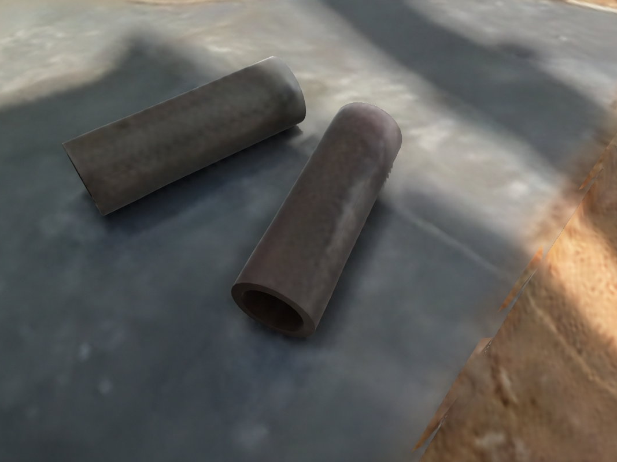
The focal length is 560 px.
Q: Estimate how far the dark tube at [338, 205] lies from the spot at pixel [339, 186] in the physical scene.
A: 7 mm
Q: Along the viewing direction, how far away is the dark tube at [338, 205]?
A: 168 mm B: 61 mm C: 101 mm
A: A
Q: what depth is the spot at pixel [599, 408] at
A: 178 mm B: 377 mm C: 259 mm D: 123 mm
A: A
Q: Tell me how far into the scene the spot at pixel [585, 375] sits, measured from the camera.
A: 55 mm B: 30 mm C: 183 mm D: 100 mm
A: C
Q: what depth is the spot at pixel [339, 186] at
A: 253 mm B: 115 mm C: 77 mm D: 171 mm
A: D
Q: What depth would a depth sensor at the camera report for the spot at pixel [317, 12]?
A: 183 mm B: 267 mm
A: B
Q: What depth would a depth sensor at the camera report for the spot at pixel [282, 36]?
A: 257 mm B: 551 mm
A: A
